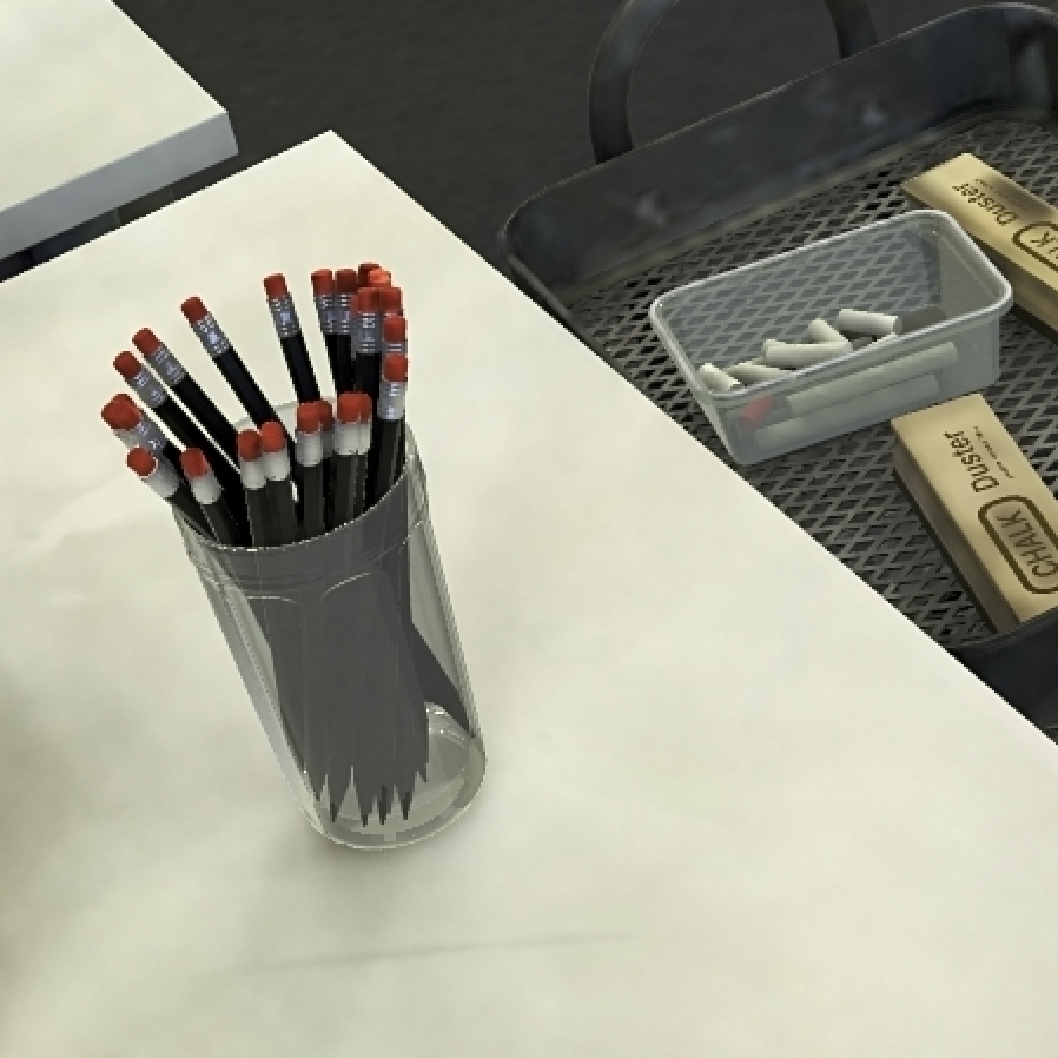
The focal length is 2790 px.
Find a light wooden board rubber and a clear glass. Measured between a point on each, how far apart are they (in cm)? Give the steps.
Light wooden board rubber: at (983, 479), depth: about 107.9 cm
Clear glass: at (338, 672), depth: about 86.6 cm
Gap in the image plane: about 25.8 cm
Depth gap = 107.9 - 86.6 = 21.3 cm
Distance = sqrt(gap in the image plane^2 + depth gap^2) = sqrt(25.8^2 + 21.3^2) = 33.5 cm
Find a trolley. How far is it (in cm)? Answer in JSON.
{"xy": [726, 168], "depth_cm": 131.7}
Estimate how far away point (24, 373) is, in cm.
122.1
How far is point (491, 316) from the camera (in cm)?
116.0
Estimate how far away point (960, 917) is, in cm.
83.2
